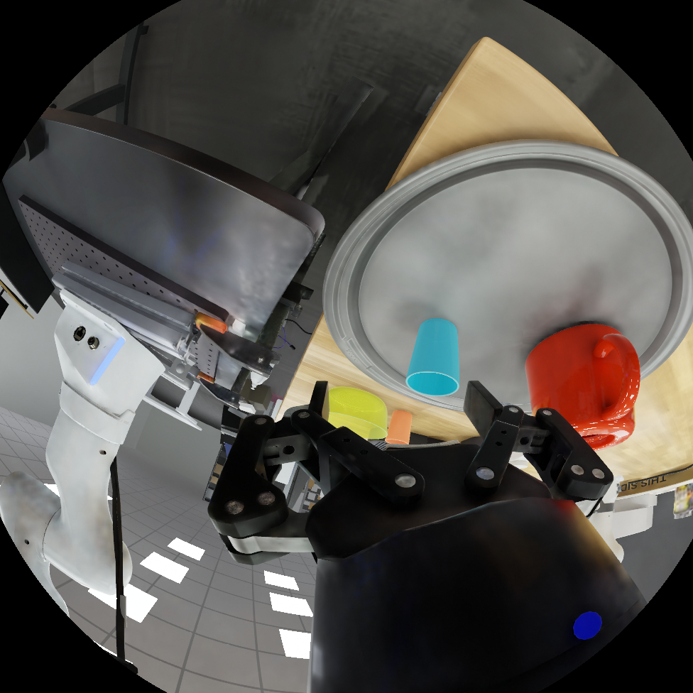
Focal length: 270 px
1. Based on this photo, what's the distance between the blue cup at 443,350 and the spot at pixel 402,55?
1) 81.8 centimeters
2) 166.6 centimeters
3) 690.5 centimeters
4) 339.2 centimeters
1
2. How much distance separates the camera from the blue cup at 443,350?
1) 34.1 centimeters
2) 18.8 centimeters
2
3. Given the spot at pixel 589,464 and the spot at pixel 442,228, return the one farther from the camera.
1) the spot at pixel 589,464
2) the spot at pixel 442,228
2
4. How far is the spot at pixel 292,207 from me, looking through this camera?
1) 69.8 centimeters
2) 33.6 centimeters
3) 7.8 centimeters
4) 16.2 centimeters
4
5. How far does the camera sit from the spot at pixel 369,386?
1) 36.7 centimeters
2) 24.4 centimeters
1
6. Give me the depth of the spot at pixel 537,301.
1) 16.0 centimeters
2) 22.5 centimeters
1
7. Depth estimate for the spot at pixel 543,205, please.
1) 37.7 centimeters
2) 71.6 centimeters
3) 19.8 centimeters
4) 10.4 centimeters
4
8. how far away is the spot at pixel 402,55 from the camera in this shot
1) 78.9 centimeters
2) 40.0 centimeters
2
